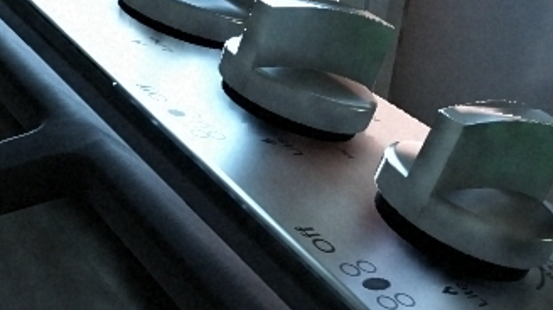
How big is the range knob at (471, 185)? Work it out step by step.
True span: about 4.3 cm
Edges: (457, 269), (486, 101)
Span in the image = sqrt((486 - 457)^2 + (269 - 101)^2) = 170 px
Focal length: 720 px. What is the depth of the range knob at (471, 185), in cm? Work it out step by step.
Distance = focal length * true span / span in the image = 720 * 4.3 / 170 = 18.2 cm
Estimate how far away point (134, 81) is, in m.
0.197
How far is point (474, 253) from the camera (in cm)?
17.0
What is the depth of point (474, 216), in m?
0.169
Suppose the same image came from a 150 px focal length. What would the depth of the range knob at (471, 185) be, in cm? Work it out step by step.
Distance = focal length * true span / span in the image = 150 * 4.3 / 170 = 3.8 cm
